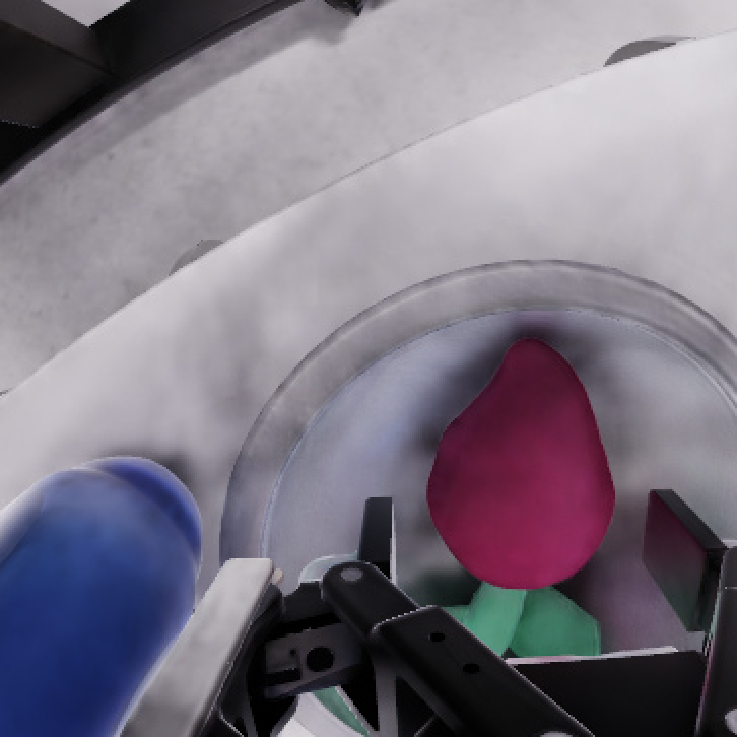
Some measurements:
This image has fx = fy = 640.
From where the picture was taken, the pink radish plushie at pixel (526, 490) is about 16.2 centimetres away.
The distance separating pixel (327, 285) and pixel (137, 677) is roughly 9.0 centimetres.
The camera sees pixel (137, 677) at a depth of 10.0 centimetres.
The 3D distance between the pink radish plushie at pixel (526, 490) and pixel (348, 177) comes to 9.1 centimetres.
